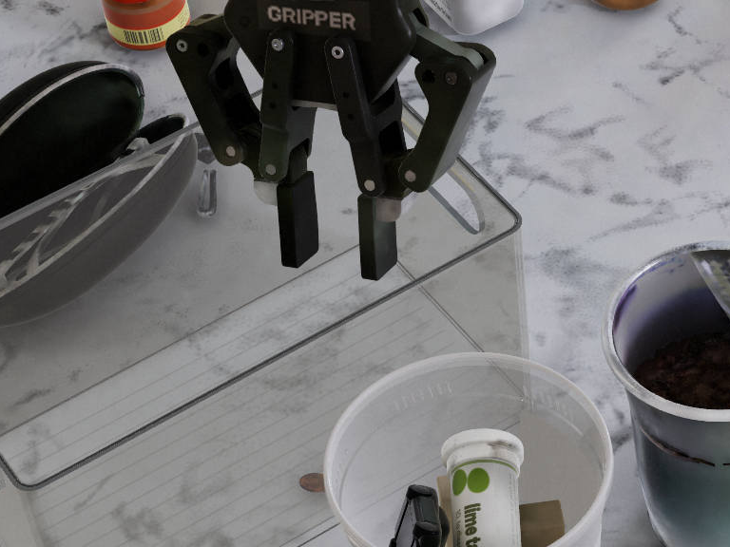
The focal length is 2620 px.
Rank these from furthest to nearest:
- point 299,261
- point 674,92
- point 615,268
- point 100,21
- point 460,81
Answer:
point 100,21
point 674,92
point 615,268
point 299,261
point 460,81

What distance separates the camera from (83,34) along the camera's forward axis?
1465mm

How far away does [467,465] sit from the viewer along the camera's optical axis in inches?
42.77

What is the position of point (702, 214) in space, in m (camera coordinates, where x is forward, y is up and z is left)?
(1.316, 0.030, -0.170)

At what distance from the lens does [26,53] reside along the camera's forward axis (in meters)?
1.46

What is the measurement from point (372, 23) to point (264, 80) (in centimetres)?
5.3

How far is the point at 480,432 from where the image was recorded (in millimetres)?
1089

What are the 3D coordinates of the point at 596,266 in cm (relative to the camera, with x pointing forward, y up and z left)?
(129.9, 0.4, -11.5)

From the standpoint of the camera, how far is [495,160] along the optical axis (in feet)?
4.46

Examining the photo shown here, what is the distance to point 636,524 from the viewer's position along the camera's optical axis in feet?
3.89

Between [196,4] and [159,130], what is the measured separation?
4.87 inches

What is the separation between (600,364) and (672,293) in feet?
0.41

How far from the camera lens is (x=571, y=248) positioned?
1.31 metres

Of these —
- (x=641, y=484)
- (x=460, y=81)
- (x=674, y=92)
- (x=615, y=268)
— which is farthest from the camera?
(x=674, y=92)

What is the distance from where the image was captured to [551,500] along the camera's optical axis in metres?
1.10

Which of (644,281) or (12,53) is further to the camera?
(12,53)

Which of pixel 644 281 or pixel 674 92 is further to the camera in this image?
pixel 674 92

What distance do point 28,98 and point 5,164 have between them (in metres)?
0.06

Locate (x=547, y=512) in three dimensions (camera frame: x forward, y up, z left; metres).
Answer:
(1.099, -0.100, -0.077)

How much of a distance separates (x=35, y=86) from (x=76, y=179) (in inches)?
3.04

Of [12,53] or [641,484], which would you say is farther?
[12,53]

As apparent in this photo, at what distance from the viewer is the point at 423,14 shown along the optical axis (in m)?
1.03

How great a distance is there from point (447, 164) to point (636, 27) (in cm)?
40.1
